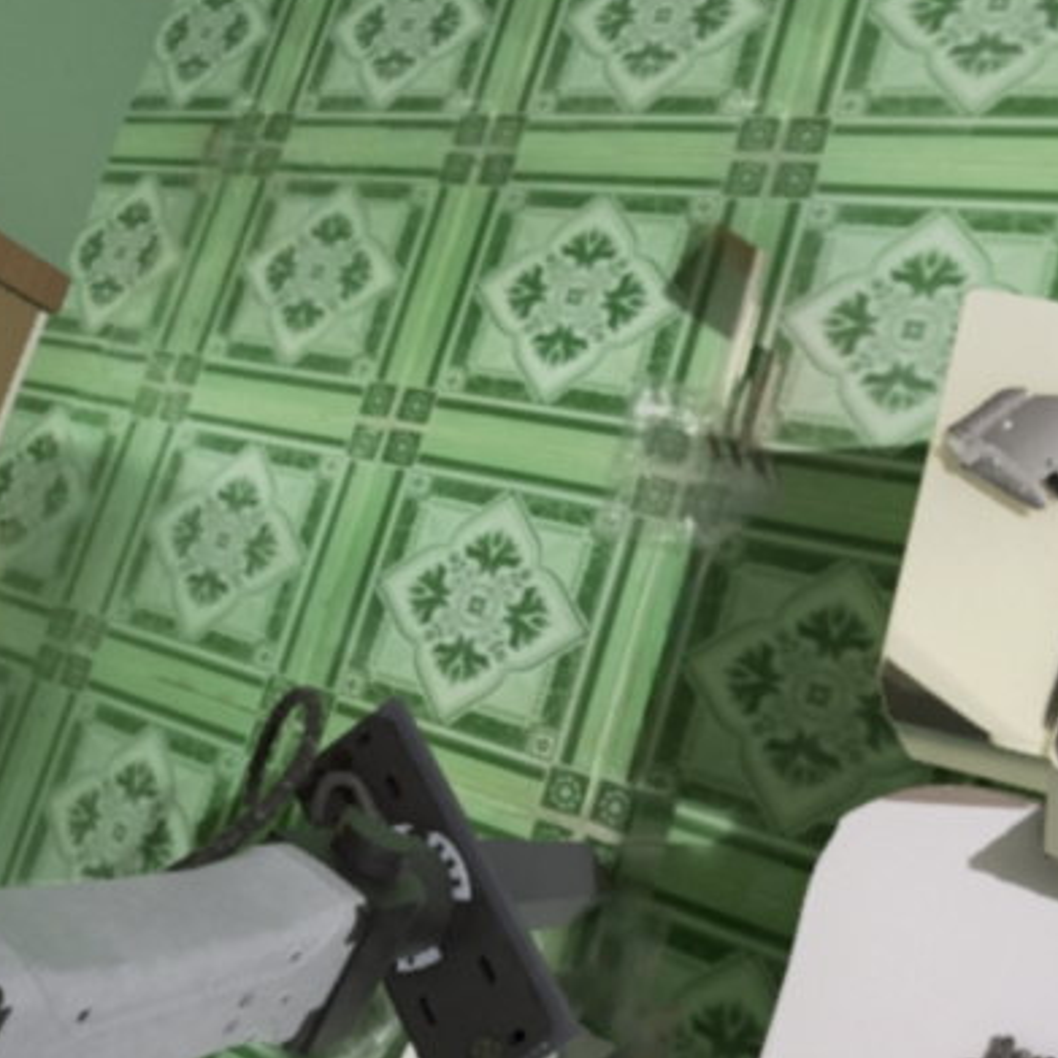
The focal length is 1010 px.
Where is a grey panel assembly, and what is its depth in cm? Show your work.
Position in the image: (1051, 442)
Edge pixels: (1032, 508), (1045, 395)
Size in pixels = √((1045 - 1032)² + (508 - 395)²) = 114 px
True size ≈ 6.2 cm
Distance from the camera = focal length × true size / size in pixels = 1010 × 6.2 / 114 = 54.9 cm
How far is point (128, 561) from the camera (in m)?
1.07
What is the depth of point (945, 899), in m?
0.47
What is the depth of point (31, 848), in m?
1.02
